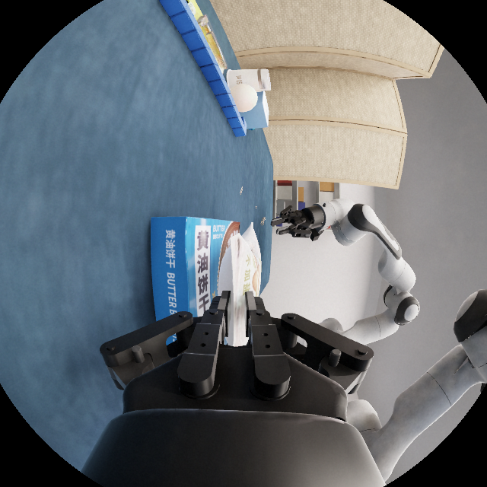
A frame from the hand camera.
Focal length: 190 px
From the fingertips, how far forward (along the gripper axis) is the blue snake puzzle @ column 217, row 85?
Approximately 13cm
What side-to-side motion aligns the claw with the blue snake puzzle?
4cm left
After going 10cm forward, am I still short of the ball?
Yep
